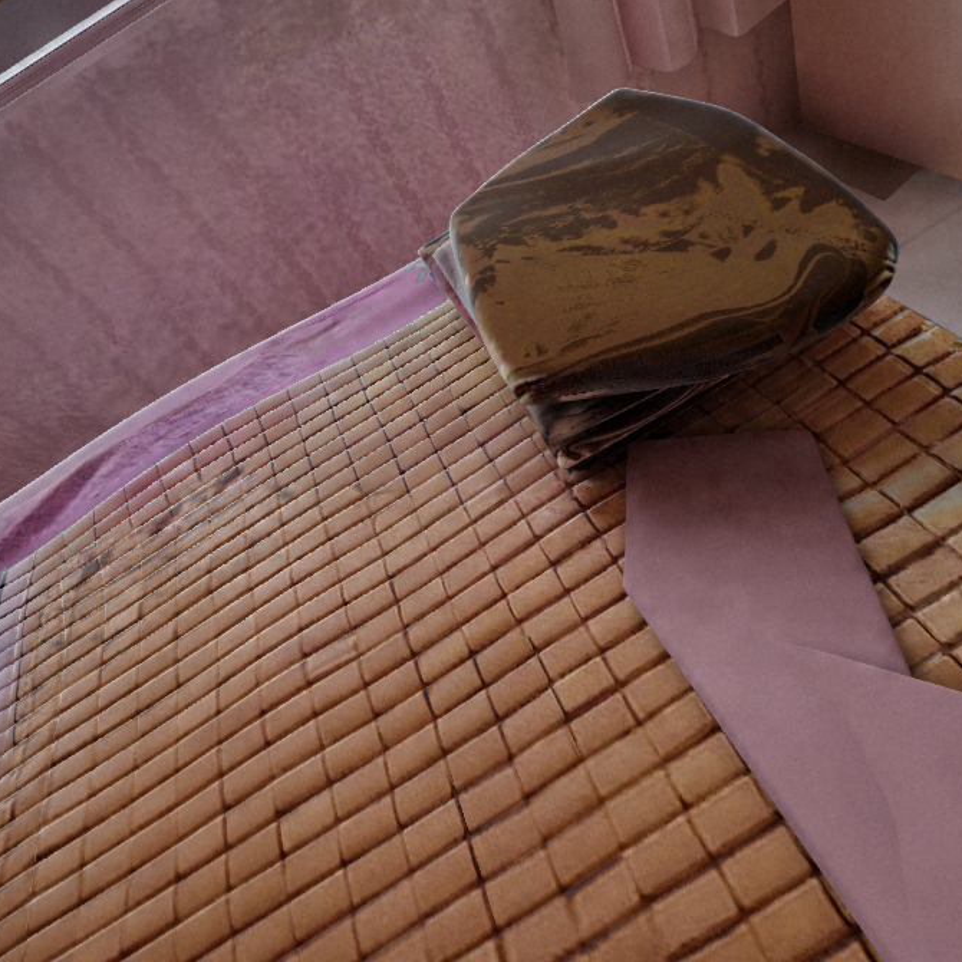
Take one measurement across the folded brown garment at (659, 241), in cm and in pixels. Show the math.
Physical span ≈ 23.2 cm
Opposite edges: (479, 332), (817, 163)
Span in the image = √((817 − 479)² + (332 − 163)²) = 378 px
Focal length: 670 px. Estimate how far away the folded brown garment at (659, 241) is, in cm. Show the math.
Distance from the camera = focal length × physical span ÷ span in the image = 670 × 23.2 ÷ 378 = 41.1 cm
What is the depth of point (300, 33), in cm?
108.6
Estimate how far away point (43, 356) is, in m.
1.233
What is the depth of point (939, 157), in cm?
122.1
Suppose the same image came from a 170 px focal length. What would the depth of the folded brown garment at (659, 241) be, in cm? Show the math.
Distance from the camera = focal length × physical span ÷ span in the image = 170 × 23.2 ÷ 378 = 10.4 cm
